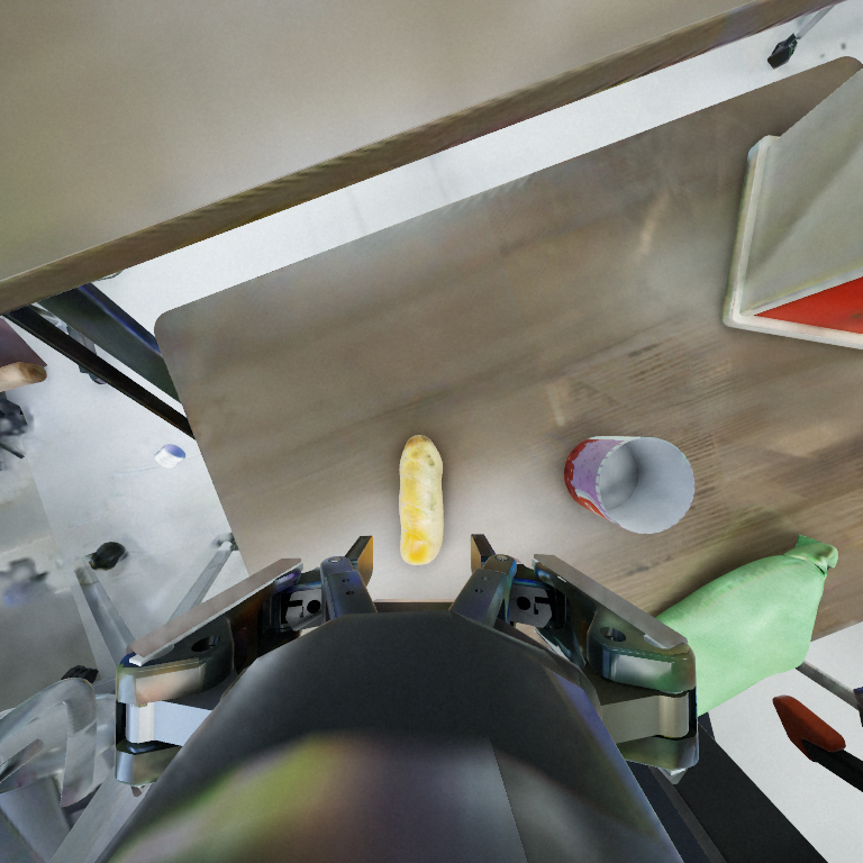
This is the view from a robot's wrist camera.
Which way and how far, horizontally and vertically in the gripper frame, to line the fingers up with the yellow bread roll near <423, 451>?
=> Left by 0.1 centimeters and up by 5.5 centimeters
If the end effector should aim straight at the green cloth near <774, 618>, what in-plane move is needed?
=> Right by 25.3 centimeters and down by 6.6 centimeters
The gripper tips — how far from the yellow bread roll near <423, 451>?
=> About 7.5 centimeters
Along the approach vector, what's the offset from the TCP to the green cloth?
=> About 4.5 centimeters
